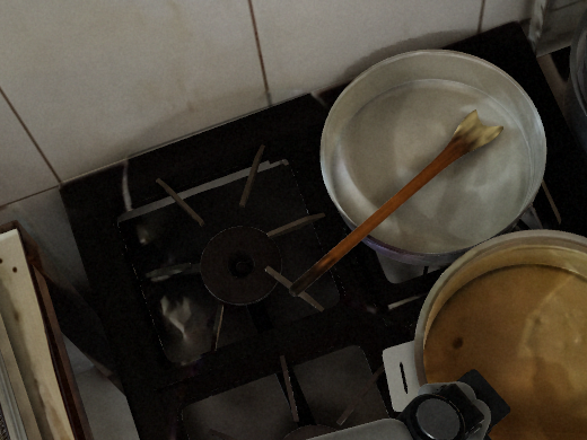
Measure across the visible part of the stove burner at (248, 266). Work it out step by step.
Actual size: about 11.8 cm
Edges: (200, 266), (281, 266)
Size in the image = 281 - 200 = 81 px
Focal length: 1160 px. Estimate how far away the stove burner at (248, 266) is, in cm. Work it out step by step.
Distance from the camera = focal length * actual size / size in the image = 1160 * 11.8 / 81 = 169.0 cm
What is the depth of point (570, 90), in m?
1.638
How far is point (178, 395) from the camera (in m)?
1.586
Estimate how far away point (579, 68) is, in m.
1.661
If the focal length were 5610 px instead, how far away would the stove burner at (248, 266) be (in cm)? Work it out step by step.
Distance from the camera = focal length * actual size / size in the image = 5610 * 11.8 / 81 = 817.3 cm
